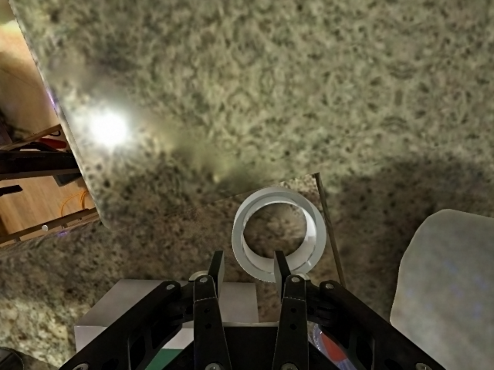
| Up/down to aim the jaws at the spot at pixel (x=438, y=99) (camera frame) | Up |
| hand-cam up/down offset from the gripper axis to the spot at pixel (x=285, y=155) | Up by 8.8 cm |
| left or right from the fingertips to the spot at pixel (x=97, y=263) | Left |
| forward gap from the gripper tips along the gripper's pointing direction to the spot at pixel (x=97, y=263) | 6.3 cm |
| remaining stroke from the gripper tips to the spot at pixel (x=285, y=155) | 6.7 cm |
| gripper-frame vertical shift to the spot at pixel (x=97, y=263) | Down by 4.0 cm |
